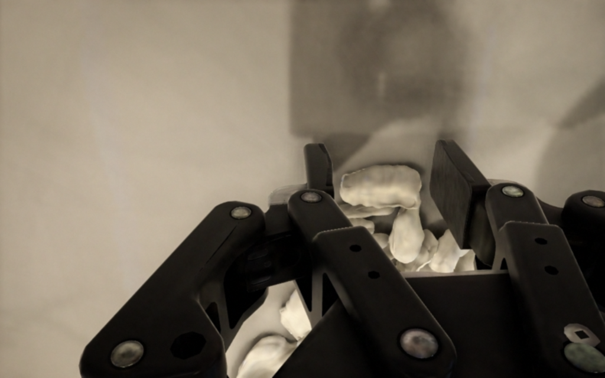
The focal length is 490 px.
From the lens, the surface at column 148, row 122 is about 17.1 centimeters away.
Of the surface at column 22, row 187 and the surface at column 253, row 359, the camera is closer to the surface at column 22, row 187.
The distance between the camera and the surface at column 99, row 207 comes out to 18.6 centimeters.
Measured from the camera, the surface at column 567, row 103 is 17.6 centimeters away.
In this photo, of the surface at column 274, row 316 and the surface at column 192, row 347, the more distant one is the surface at column 274, row 316.
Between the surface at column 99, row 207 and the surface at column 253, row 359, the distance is 9.4 centimeters.
